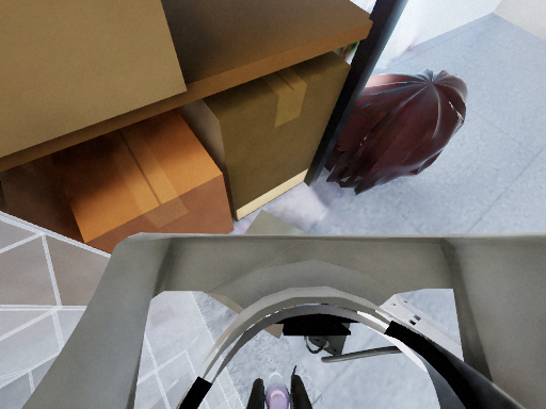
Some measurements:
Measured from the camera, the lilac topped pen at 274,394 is 7.6 cm away.
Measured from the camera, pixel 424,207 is 62.3 cm away.
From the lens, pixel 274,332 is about 41.7 cm away.
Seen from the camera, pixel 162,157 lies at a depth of 31.9 cm.
